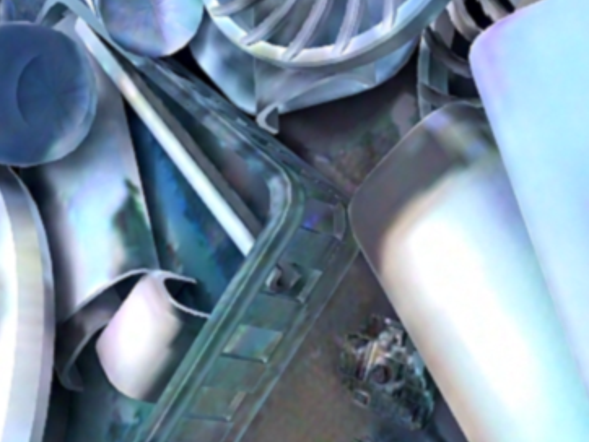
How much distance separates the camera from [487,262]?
4.59 inches

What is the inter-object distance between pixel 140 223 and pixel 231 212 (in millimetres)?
33

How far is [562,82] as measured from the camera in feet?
0.342

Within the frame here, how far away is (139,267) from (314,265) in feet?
0.159

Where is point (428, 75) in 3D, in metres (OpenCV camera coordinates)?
(0.024, -0.026, 0.145)

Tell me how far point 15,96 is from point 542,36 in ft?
0.361

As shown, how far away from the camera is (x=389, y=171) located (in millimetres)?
133

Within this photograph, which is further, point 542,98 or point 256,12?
point 256,12

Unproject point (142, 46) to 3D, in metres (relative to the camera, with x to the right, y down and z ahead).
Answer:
(-0.035, -0.040, 0.186)

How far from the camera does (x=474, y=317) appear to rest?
4.56 inches

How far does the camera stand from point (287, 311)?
156 mm

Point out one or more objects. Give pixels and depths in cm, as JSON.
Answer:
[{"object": "white strip", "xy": [183, 145], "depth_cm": 18.2}]

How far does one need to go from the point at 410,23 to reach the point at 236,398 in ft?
0.263

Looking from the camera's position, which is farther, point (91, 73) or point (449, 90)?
point (91, 73)

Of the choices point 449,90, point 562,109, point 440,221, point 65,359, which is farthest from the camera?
point 65,359

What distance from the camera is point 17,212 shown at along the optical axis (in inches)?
7.43

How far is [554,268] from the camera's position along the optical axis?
101mm

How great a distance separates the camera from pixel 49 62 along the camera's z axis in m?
0.175
